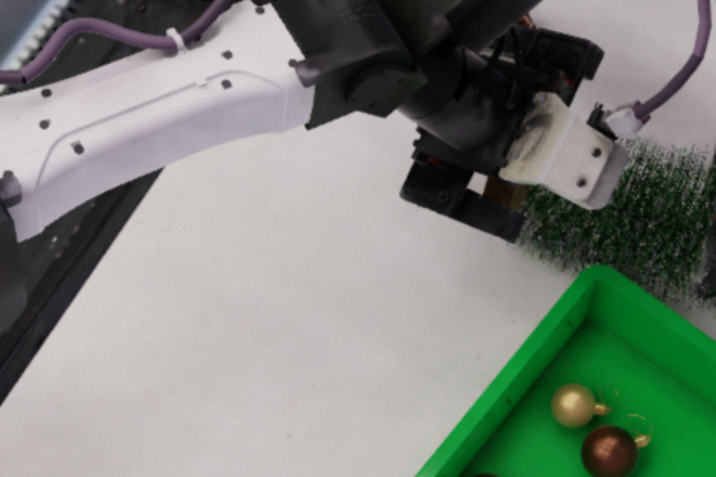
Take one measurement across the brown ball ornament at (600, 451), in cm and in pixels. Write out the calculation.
Real span ≈ 3.9 cm
Endpoints: (580, 446), (636, 460)
Span in pixels = √((636 - 580)² + (460 - 446)²) = 58 px
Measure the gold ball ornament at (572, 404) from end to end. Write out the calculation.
Real span ≈ 3.0 cm
Endpoints: (554, 414), (592, 395)
Span in pixels = √((592 - 554)² + (414 - 395)²) = 42 px
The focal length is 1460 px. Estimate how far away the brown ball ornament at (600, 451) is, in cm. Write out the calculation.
Distance = focal length · real span / span in pixels = 1460 · 3.9 / 58 = 98.2 cm
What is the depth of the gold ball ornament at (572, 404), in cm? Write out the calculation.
Distance = focal length · real span / span in pixels = 1460 · 3.0 / 42 = 104.3 cm
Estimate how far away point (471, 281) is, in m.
1.076
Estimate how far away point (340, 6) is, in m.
0.798
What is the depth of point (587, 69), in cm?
93.9
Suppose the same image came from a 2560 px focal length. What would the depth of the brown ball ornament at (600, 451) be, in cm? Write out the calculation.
Distance = focal length · real span / span in pixels = 2560 · 3.9 / 58 = 172.1 cm
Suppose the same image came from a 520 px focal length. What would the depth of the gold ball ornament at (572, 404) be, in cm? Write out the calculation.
Distance = focal length · real span / span in pixels = 520 · 3.0 / 42 = 37.1 cm
